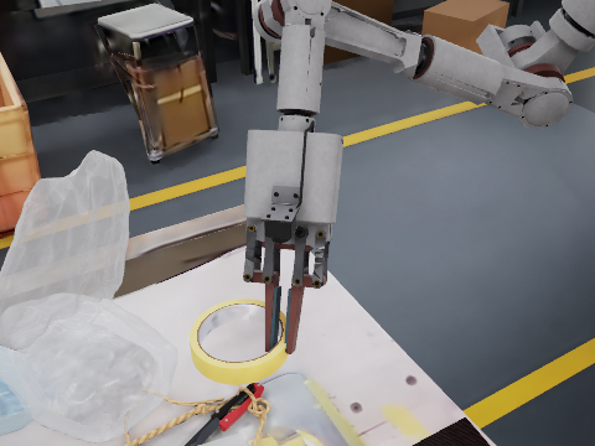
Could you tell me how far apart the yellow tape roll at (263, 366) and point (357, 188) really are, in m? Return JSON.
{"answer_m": 1.90}
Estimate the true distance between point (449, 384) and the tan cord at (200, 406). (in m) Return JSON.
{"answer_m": 1.18}
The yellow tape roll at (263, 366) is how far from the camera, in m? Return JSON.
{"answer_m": 0.57}
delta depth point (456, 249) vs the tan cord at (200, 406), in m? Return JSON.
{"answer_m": 1.50}
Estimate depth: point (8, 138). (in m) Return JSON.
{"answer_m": 1.94}
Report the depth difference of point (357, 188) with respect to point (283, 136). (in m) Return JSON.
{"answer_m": 1.86}
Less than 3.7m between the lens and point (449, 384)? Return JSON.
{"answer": true}
